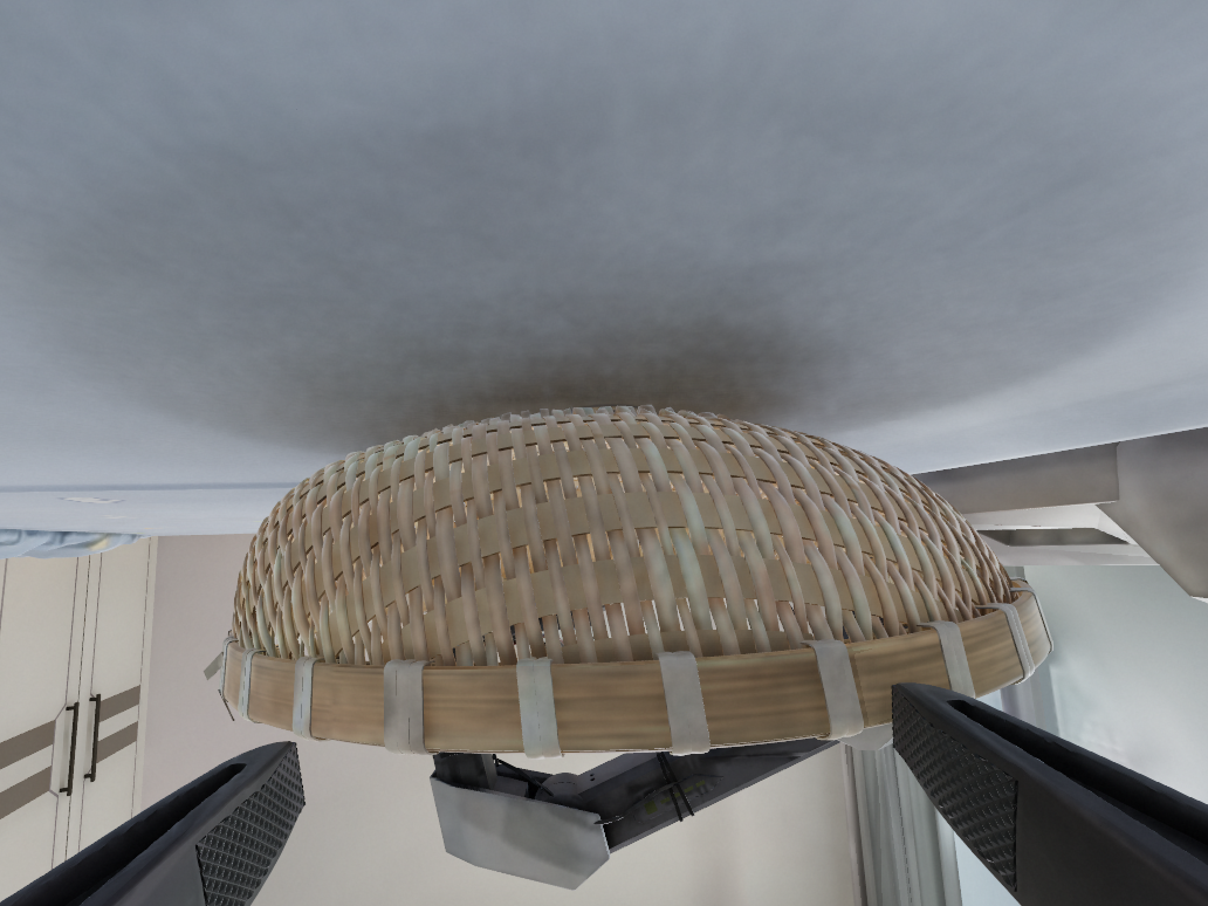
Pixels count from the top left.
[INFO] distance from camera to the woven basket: 11.9 cm.
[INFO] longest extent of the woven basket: 19.4 cm.
